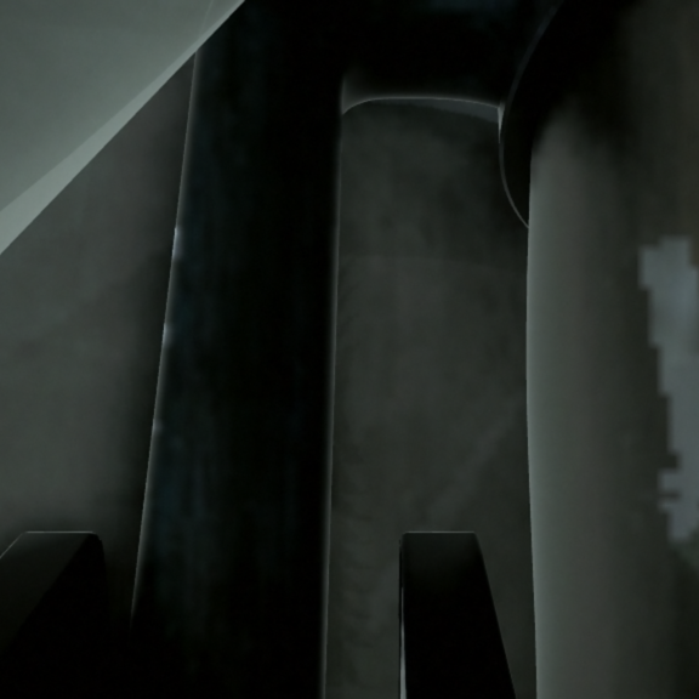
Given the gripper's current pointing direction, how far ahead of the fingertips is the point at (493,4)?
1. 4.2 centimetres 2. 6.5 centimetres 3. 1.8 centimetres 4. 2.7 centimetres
1
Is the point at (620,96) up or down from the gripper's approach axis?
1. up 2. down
1
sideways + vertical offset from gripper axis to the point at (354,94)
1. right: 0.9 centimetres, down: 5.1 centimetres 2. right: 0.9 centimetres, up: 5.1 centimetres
2
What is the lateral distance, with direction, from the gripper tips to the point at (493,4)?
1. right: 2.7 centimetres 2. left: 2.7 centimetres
1
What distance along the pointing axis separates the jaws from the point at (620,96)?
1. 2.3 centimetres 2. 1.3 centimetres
1
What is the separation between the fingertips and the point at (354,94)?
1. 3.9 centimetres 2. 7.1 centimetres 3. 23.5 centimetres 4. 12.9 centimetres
2
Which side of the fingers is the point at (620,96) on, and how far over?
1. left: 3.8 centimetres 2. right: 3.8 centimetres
2
